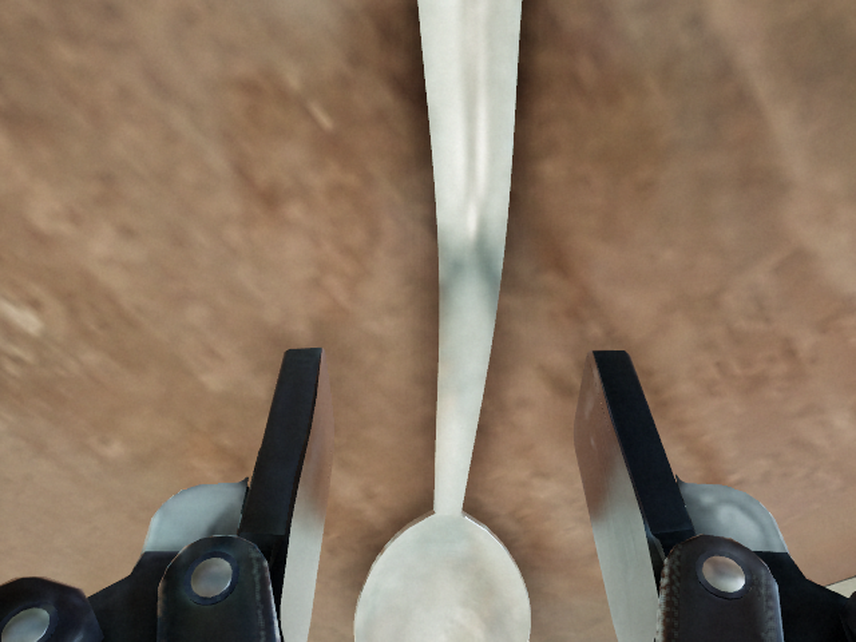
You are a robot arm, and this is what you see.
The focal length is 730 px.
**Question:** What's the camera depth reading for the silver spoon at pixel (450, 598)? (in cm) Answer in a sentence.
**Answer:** I'd estimate 18.2 centimeters.

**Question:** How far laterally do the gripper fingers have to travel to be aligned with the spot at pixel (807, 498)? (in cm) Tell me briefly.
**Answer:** About 8.1 centimeters right.

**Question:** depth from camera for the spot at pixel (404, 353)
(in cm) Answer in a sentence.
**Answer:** The depth is 14.0 centimeters.

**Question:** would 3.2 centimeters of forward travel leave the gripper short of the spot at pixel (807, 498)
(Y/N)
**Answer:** N

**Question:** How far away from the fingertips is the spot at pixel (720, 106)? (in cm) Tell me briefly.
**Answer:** 6.0 centimeters from the fingertips.

